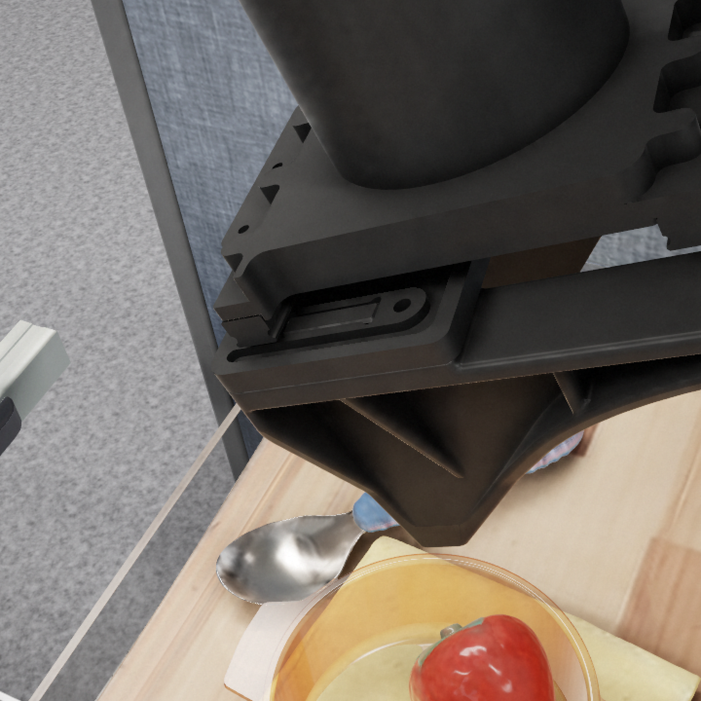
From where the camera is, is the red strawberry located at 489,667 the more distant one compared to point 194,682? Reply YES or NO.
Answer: NO
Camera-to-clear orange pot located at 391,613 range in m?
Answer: Around 0.328 m
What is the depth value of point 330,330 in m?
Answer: Around 0.197 m
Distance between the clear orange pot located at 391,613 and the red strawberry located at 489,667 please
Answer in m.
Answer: Around 0.050 m
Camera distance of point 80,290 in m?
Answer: Around 1.394 m
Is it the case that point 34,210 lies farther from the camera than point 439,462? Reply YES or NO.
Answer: YES
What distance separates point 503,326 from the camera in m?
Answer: Around 0.186 m
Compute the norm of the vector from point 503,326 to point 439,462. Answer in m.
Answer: Around 0.052 m
